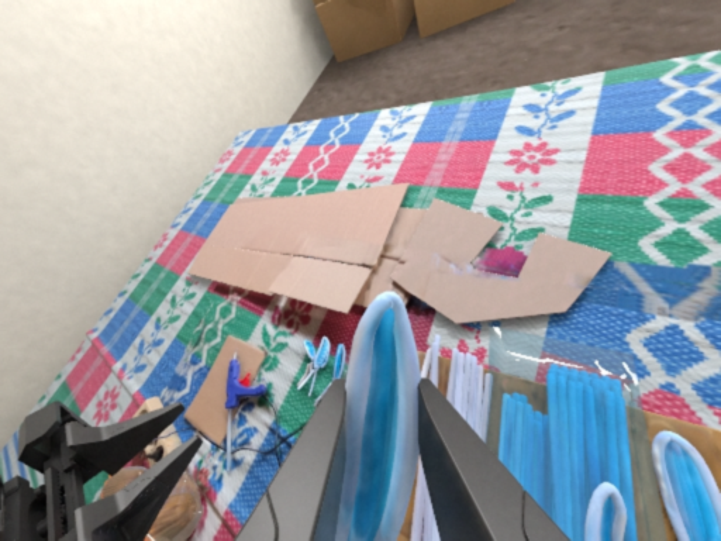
The flattened cardboard box at (245, 257) is at a depth of 87.3cm.
The actual distance between the long white stick at (459, 403) and the point at (292, 192) is close to 92.3cm.
Ranking the long white stick at (459, 403) and the point at (292, 192) by depth, the farther comes out as the point at (292, 192).
